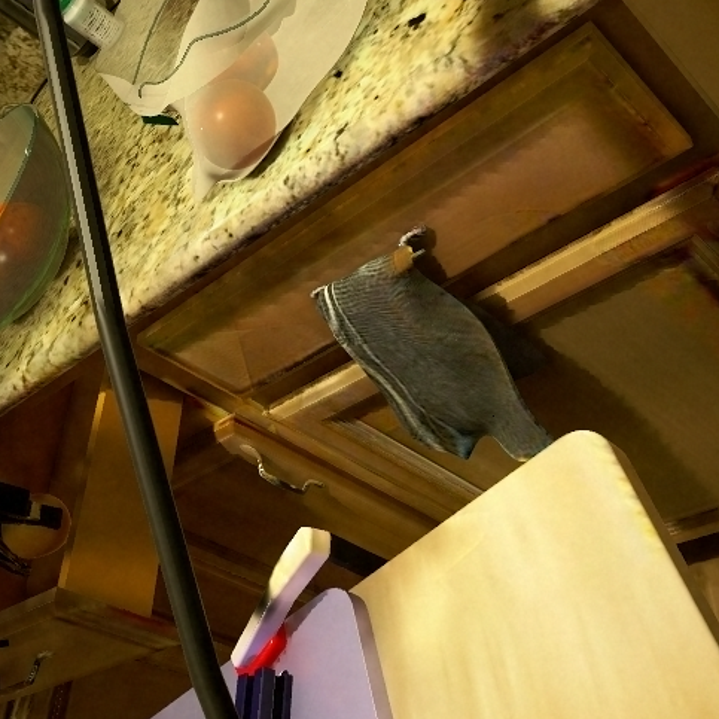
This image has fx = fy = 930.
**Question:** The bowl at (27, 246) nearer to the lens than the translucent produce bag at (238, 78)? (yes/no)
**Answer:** No.

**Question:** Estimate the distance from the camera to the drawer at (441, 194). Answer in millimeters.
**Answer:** 705

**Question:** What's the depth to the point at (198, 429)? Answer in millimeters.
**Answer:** 1045

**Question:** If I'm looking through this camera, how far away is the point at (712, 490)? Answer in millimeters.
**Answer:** 1108

